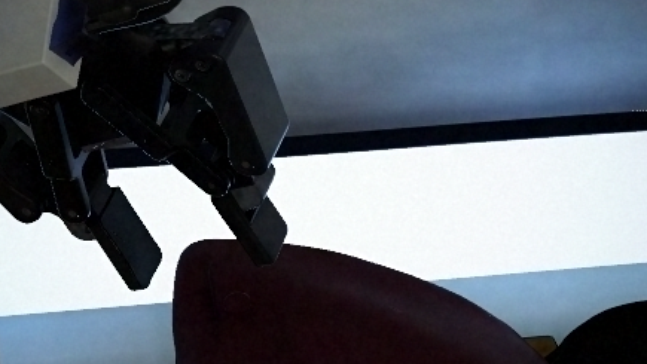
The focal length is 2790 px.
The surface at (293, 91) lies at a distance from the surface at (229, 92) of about 1.0ft.
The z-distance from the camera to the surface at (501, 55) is 4.3ft.
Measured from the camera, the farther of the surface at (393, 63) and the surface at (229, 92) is the surface at (393, 63).
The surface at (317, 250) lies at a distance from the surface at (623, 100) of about 0.7ft.
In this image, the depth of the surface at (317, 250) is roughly 3.9ft.
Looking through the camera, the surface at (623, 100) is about 4.4ft away.
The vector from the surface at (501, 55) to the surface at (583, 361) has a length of 0.5ft.
